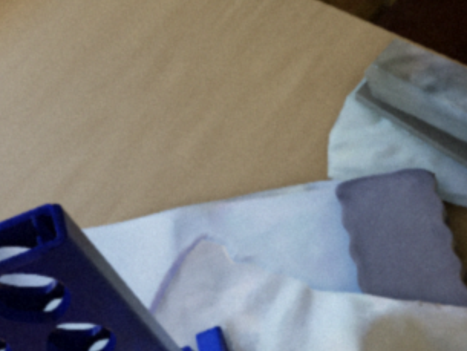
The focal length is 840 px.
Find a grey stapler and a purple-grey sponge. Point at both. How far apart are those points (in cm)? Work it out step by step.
Grey stapler: at (406, 78), depth ~ 48.4 cm
Purple-grey sponge: at (385, 226), depth ~ 47.0 cm
Offset in the image plane ~ 8.5 cm
Depth offset = 48.4 - 47.0 = 1.4 cm
Total distance = sqrt(offset in the image plane**2 + depth offset**2) = sqrt(8.5**2 + 1.4**2) = 8.6 cm
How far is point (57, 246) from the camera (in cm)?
27.0
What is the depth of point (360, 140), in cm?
52.5
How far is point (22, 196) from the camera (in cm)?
59.5
